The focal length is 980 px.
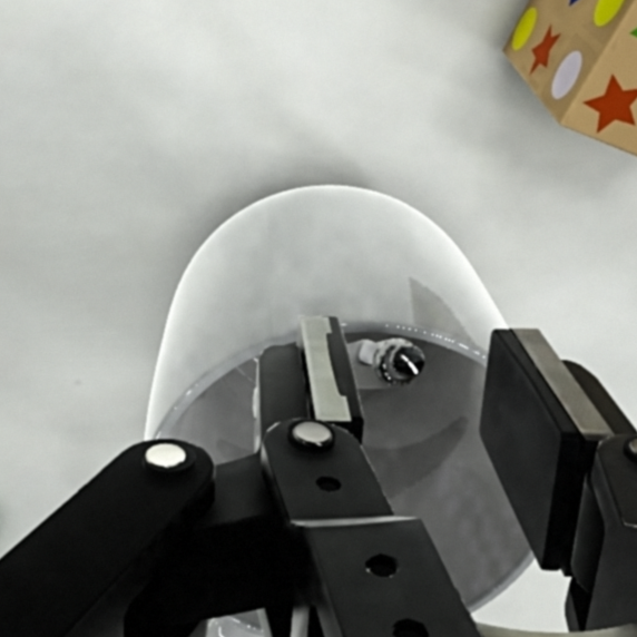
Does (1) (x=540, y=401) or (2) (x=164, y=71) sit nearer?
(1) (x=540, y=401)

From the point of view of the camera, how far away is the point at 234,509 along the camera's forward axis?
116mm

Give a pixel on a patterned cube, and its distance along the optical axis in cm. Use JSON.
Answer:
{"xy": [627, 9], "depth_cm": 20.7}

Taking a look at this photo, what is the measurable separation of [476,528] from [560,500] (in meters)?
0.110

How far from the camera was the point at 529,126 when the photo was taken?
0.907 feet

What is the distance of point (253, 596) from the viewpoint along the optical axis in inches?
4.72

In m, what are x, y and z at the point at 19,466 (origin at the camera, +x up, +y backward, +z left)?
(-0.050, -0.326, 0.101)

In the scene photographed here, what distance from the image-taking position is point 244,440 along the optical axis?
28.2cm

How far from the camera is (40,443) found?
0.322 m

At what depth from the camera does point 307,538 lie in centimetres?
9.8

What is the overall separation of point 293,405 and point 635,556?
51 millimetres

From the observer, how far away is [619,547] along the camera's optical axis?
0.371ft

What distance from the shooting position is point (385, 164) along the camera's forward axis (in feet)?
0.914

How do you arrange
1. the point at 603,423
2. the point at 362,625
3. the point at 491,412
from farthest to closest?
the point at 491,412 > the point at 603,423 > the point at 362,625

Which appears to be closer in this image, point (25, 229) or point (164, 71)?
point (164, 71)

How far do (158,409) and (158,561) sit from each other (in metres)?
0.103

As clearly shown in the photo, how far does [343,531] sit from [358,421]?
34 mm

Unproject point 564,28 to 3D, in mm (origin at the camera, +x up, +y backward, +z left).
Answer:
(67, -232, -57)
